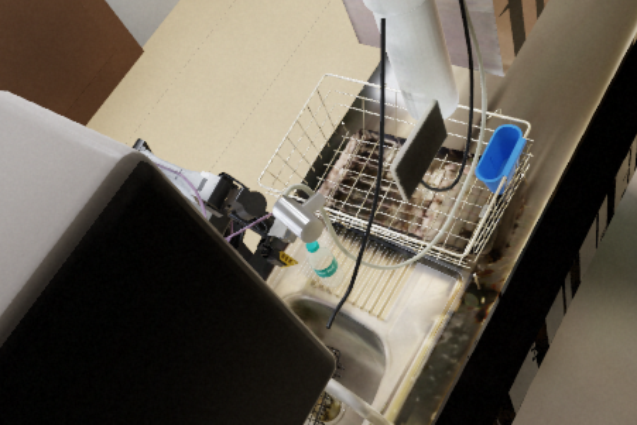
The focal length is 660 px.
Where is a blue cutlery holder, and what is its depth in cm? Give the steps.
Position in the image: (504, 140)
Endpoints: (487, 186), (516, 127)
Apparent size = √((516 − 487)² + (186 − 127)²) = 66 px
Real size ≈ 14.7 cm
Distance = focal length × real size / apparent size = 660 × 14.7 / 66 = 147.0 cm
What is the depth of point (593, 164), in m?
2.175
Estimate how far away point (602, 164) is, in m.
2.163
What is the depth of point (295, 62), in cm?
335.8
